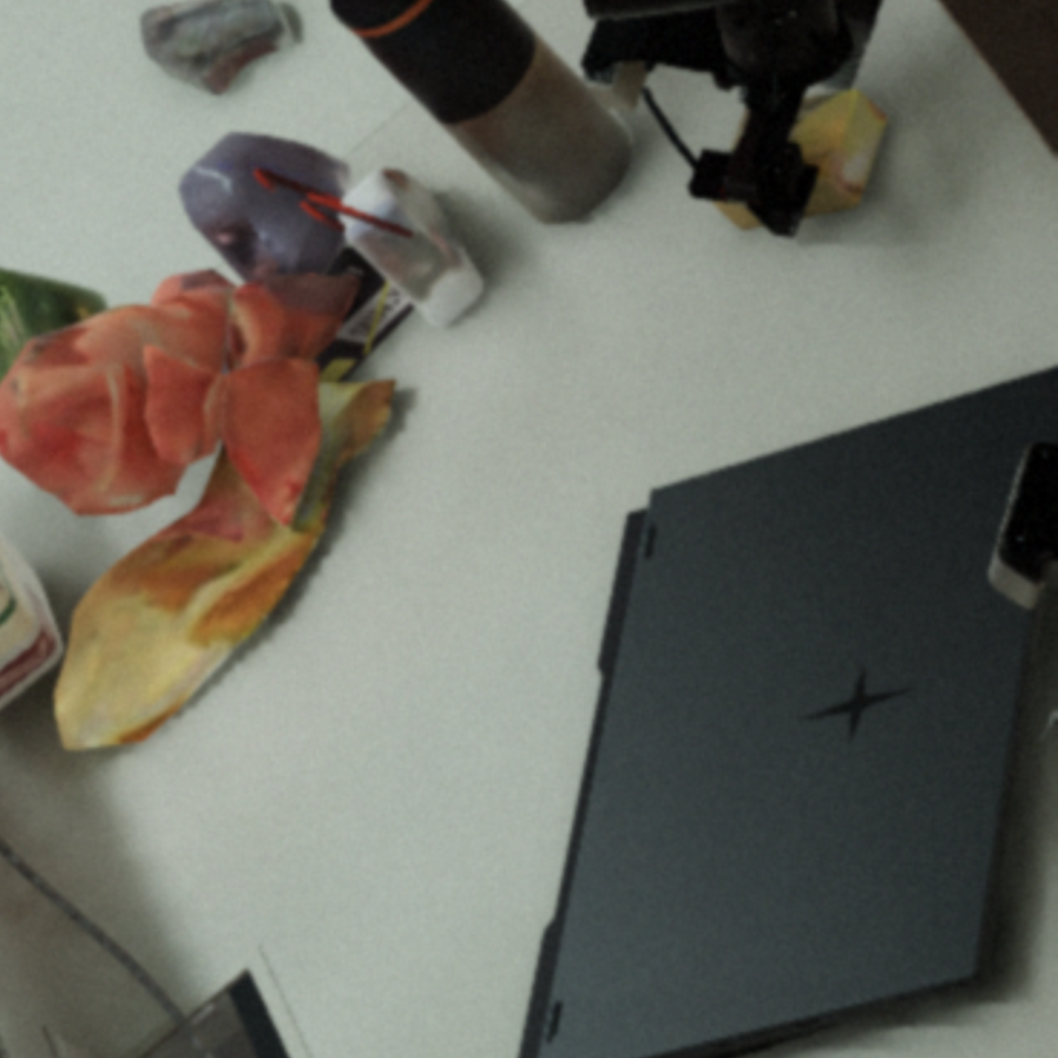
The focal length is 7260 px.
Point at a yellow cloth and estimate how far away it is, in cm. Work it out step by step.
Pixel: (196, 585)
Opposite edges: (60, 732), (383, 379)
Apparent size = sqrt((383 - 60)^2 + (732 - 379)^2) = 478 px
Actual size: about 25.0 cm
Distance = focal length * actual size / apparent size = 7260 * 25.0 / 478 = 379.7 cm
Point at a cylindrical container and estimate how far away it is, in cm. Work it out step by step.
Pixel: (487, 81)
Opposite edges: (434, 118), (530, 25)
Apparent size = sqrt((530 - 434)^2 + (118 - 25)^2) = 134 px
Actual size: about 6.9 cm
Distance = focal length * actual size / apparent size = 7260 * 6.9 / 134 = 373.8 cm
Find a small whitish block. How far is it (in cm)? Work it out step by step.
Pixel: (452, 283)
Opposite edges: (356, 184), (474, 301)
Apparent size = sqrt((474 - 356)^2 + (301 - 184)^2) = 166 px
Actual size: about 8.8 cm
Distance = focal length * actual size / apparent size = 7260 * 8.8 / 166 = 384.9 cm
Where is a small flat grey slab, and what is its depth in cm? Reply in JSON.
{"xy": [208, 44], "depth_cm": 409.9}
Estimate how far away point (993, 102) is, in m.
3.636
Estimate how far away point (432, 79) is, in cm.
373.4
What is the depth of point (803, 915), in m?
3.321
